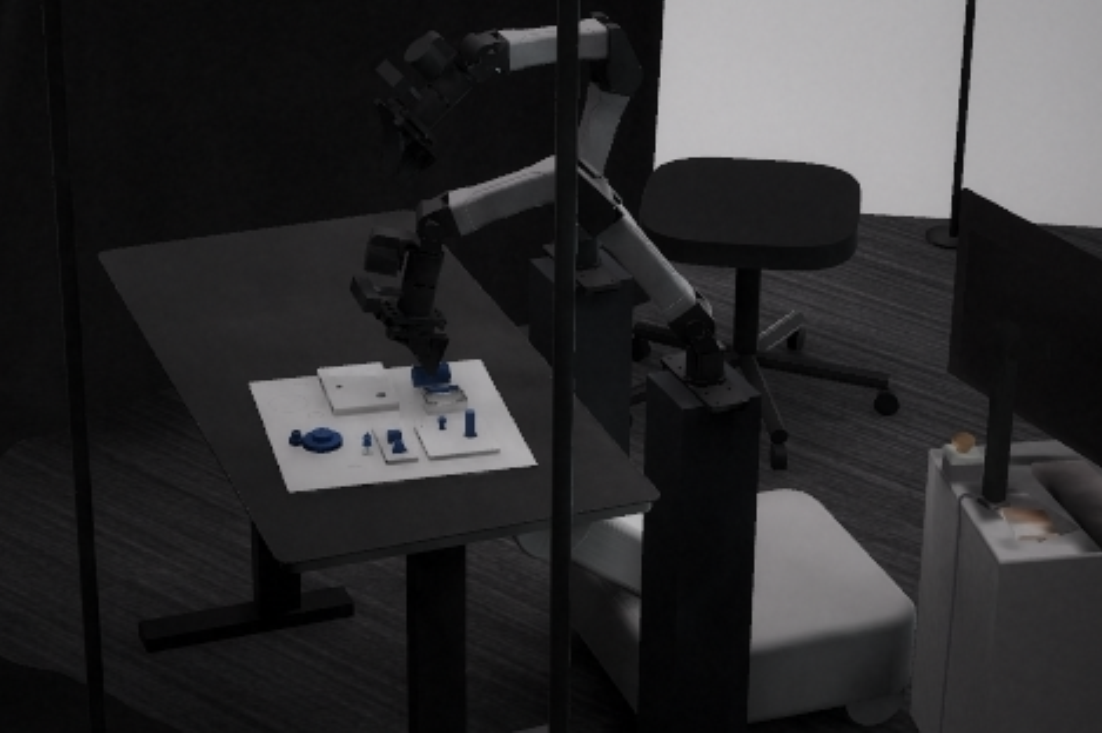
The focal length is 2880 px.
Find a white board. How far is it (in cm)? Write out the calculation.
Location: (492, 447)
Edge pixels: (268, 436), (507, 410)
Size in pixels = sqrt((507 - 268)**2 + (436 - 410)**2) = 240 px
True size ~ 38.2 cm
Distance from the camera = focal length * true size / size in pixels = 2880 * 38.2 / 240 = 458.4 cm
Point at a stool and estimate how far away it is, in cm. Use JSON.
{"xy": [706, 210], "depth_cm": 601.7}
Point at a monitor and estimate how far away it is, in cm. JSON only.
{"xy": [1091, 320], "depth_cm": 445.0}
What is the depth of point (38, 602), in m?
5.475
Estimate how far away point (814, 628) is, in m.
4.971
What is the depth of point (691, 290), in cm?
459.6
